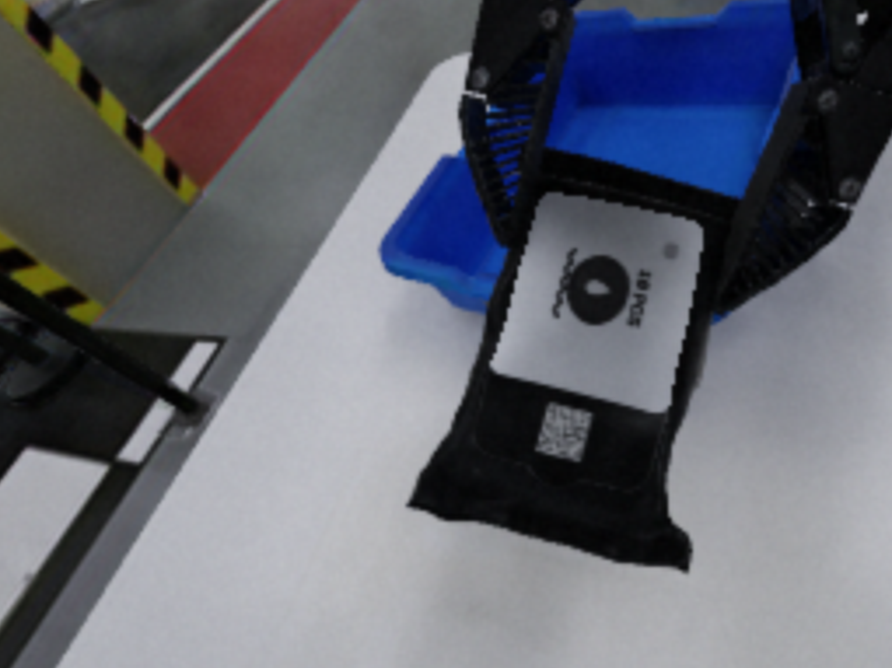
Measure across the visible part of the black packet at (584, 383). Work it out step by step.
Real size ≈ 13.0 cm
Edges: (547, 541), (636, 168)
Size in pixels = √((636 − 547)² + (541 − 168)²) = 383 px
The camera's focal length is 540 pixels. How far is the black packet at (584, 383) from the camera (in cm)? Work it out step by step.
Depth = focal length × real size / size in pixels = 540 × 13.0 / 383 = 18.3 cm
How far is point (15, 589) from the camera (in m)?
1.363
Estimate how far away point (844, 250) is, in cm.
36.0
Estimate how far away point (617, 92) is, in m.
0.512
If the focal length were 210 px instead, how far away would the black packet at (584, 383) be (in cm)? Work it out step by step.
Depth = focal length × real size / size in pixels = 210 × 13.0 / 383 = 7.1 cm
